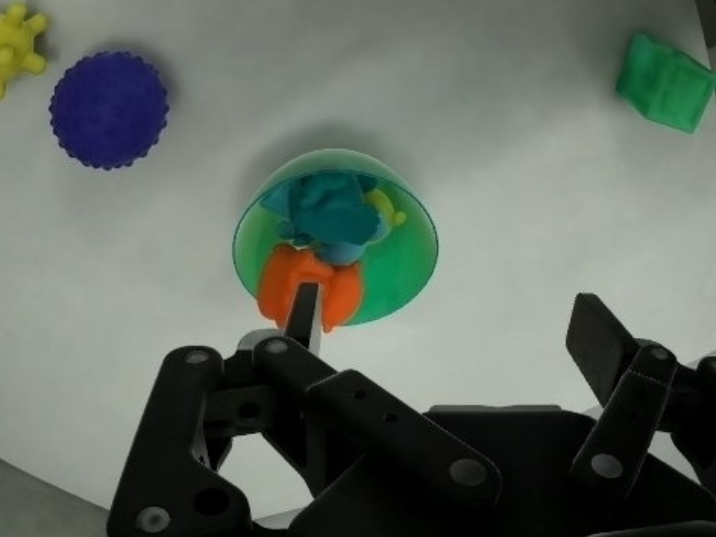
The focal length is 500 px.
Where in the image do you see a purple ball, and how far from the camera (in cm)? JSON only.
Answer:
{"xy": [100, 126], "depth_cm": 27.9}

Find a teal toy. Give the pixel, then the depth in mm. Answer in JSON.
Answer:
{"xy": [329, 193], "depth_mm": 316}

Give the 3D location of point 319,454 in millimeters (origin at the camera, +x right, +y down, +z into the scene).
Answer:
(-8, 39, 100)

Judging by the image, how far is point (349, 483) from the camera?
81 millimetres

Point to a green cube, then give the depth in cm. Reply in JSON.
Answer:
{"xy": [646, 69], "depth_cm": 31.9}

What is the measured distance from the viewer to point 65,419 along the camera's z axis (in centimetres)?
65.9

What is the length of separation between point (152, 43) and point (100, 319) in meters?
0.323

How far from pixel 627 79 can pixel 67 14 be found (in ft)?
1.407

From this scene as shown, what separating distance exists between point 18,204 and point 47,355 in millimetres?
242

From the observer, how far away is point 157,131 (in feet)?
1.033

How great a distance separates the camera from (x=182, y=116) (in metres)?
0.365

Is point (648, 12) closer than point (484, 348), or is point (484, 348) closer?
point (648, 12)

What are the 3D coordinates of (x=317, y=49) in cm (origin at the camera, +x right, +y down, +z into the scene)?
(-2.8, -15.8, 33.9)

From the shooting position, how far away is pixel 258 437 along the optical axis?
70.5 centimetres

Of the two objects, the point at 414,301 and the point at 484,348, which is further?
the point at 484,348

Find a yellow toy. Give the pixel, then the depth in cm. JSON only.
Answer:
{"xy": [12, 40], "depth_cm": 26.1}

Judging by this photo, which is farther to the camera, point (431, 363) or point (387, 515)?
point (431, 363)

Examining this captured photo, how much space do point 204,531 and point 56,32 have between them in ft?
1.244

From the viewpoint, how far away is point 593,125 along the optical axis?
0.389 meters

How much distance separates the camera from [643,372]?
10.8 cm

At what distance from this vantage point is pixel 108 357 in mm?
560
